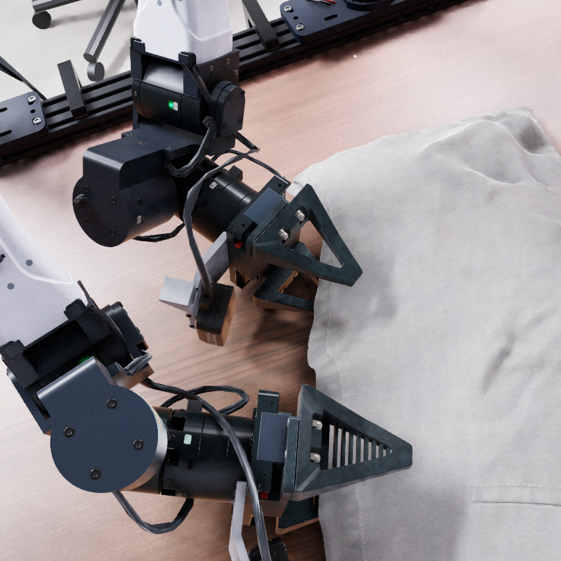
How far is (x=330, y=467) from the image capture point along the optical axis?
18.72 inches

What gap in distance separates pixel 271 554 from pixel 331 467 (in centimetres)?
8.1

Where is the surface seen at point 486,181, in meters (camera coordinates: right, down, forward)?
(0.177, -0.085, 0.586)

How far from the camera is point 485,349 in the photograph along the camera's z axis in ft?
1.600

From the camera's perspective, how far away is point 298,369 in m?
0.572

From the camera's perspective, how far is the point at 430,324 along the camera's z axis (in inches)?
20.21

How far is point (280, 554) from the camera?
416mm

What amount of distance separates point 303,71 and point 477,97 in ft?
0.646

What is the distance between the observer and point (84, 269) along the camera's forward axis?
665 millimetres

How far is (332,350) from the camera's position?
516 mm

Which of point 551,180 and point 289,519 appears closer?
point 289,519

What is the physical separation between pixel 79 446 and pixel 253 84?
0.531 metres

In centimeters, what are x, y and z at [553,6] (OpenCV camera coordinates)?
(31.2, -31.2, 78.4)

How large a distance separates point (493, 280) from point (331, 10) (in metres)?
0.417

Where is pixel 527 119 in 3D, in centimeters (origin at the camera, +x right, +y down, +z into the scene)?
(23.3, -15.1, 64.6)

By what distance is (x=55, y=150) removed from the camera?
2.514 ft

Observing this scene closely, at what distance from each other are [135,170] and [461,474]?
31.4 centimetres

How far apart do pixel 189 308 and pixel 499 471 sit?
25.2cm

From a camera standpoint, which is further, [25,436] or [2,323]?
[25,436]

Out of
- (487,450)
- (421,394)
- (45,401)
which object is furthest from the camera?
(421,394)

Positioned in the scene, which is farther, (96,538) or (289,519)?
(96,538)

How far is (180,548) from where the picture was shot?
50.3cm

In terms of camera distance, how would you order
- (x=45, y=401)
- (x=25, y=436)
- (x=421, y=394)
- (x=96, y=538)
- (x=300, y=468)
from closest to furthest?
(x=45, y=401), (x=300, y=468), (x=421, y=394), (x=96, y=538), (x=25, y=436)
